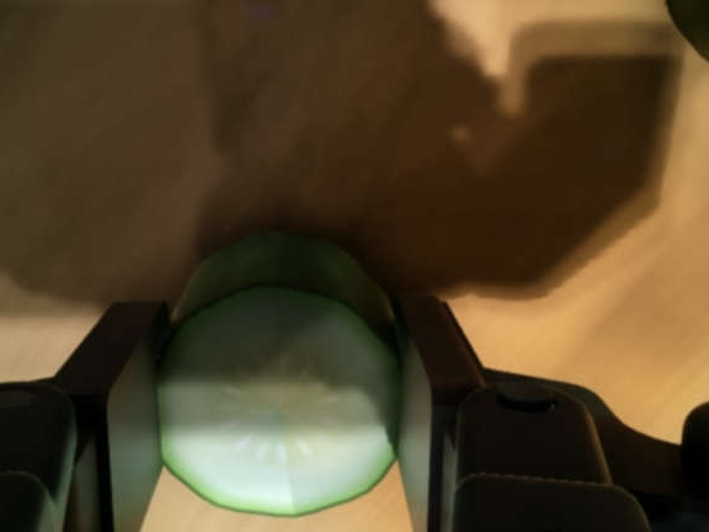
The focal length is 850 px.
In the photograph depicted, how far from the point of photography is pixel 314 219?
0.432 ft

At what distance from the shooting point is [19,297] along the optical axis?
134 millimetres

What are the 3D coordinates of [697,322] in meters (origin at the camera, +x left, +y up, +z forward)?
(-0.056, -0.009, 0.142)

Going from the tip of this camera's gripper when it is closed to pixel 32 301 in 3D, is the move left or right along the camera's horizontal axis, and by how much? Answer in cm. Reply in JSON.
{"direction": "left", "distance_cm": 4.1}

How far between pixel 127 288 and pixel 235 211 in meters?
0.022

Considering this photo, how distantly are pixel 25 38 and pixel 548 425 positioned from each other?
91mm

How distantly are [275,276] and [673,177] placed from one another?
2.56 inches

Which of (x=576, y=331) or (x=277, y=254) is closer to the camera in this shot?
(x=277, y=254)

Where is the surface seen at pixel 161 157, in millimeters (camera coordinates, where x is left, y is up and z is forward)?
(29, 16, 127)

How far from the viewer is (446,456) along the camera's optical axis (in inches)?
3.31

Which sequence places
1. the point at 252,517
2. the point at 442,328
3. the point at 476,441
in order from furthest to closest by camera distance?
the point at 252,517 → the point at 442,328 → the point at 476,441

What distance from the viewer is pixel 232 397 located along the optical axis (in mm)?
112

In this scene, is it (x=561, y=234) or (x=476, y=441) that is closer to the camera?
(x=476, y=441)

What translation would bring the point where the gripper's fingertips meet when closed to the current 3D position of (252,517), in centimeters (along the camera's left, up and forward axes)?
(0.8, -3.1, 2.9)

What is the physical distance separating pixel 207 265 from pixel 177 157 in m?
0.018

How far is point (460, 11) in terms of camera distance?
121 mm

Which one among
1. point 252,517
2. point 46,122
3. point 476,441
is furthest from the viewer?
point 252,517

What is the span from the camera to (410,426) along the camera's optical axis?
0.102 metres

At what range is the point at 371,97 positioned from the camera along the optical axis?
0.410ft

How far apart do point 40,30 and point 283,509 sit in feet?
0.250

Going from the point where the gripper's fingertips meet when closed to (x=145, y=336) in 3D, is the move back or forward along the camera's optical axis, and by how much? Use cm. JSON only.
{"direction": "back", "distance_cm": 2.0}

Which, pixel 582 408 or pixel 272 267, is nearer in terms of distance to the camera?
pixel 582 408

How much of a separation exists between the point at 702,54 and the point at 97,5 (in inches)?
3.39

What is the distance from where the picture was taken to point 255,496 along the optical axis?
118 mm

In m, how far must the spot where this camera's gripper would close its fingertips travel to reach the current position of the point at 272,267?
0.019

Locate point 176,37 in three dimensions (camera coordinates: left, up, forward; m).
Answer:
(0.025, 0.033, 0.120)

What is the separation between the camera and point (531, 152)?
12.9 cm
